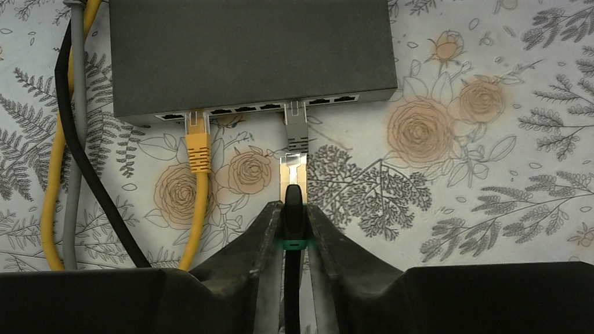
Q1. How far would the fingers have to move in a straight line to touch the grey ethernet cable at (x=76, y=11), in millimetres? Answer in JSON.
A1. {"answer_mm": 165}

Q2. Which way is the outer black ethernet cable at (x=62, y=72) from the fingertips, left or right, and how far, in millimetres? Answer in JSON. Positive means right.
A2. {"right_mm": -129}

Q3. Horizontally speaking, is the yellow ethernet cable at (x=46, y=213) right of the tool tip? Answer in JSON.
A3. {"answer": false}

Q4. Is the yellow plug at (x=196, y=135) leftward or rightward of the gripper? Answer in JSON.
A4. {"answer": "left"}

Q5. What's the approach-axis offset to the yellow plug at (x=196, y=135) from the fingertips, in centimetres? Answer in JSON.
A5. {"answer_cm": 6.4}

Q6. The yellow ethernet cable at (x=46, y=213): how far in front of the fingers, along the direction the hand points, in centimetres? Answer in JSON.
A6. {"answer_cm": 4.0}

